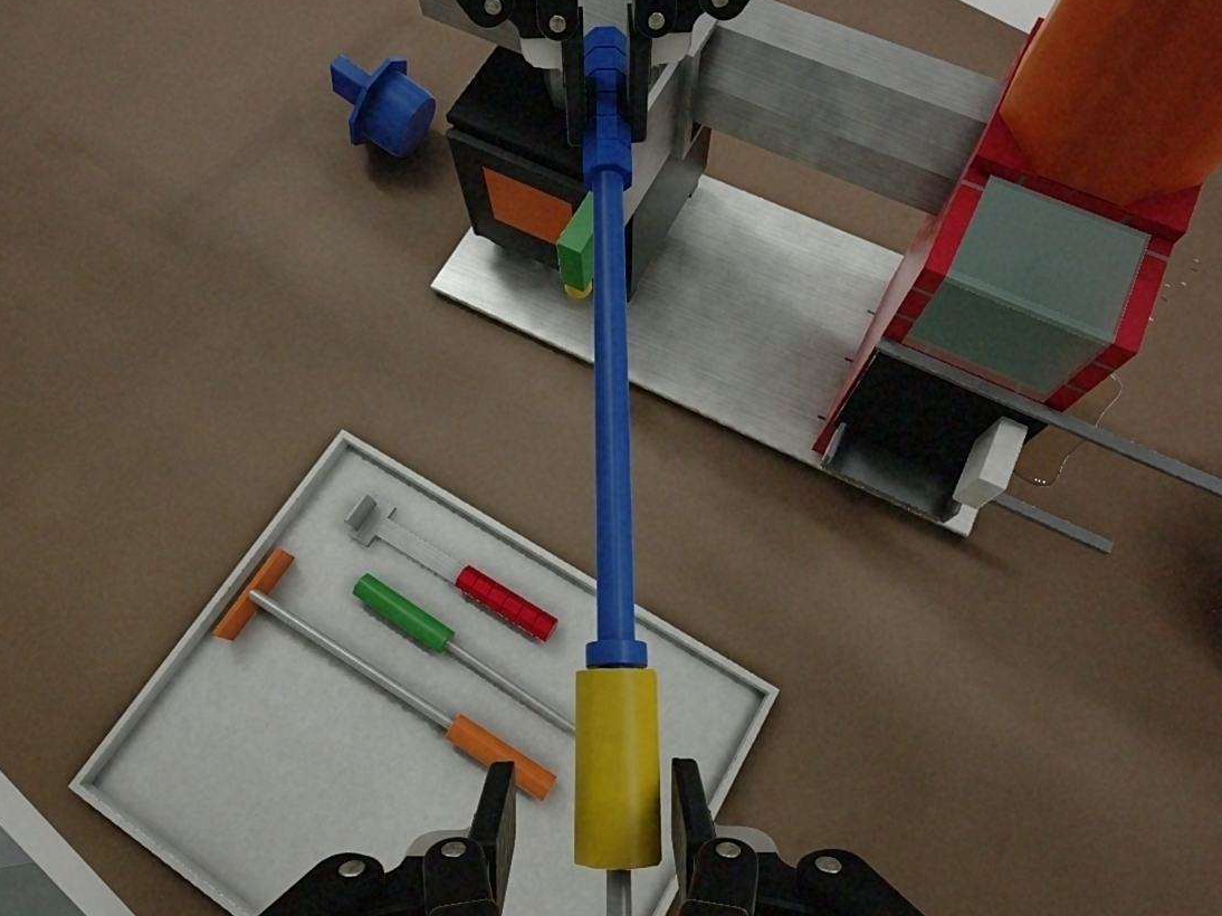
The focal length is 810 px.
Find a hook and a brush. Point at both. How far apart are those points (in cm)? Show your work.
Hook: at (430, 631), depth: about 43.8 cm
Brush: at (623, 711), depth: about 19.4 cm
Offset across the image: about 10.5 cm
Depth offset = 43.8 - 19.4 = 24.4 cm
Straight-line distance = sqrt(offset across the image^2 + depth offset^2) = sqrt(10.5^2 + 24.4^2) = 26.6 cm
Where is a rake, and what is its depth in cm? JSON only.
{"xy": [484, 745], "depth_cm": 41.5}
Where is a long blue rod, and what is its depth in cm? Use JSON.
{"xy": [603, 184], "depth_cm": 25.8}
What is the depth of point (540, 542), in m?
0.474
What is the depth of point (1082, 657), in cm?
44.4
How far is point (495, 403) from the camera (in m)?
0.506
